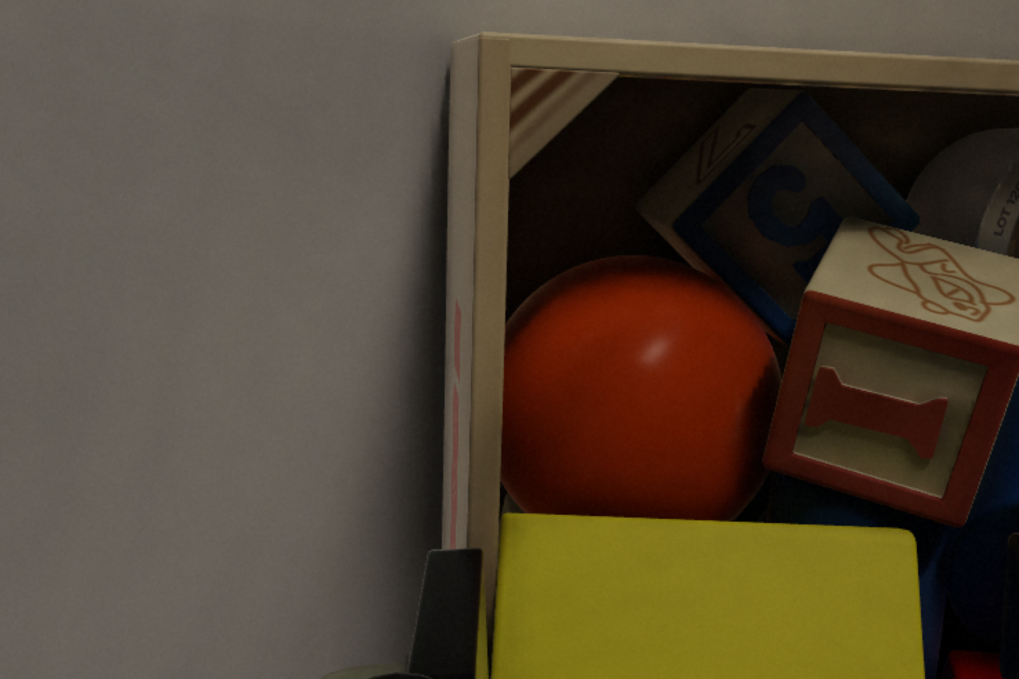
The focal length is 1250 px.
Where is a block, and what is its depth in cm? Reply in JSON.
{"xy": [873, 367], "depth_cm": 17.1}
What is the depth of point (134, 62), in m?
0.212
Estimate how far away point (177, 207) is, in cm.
21.9
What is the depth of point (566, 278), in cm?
19.9
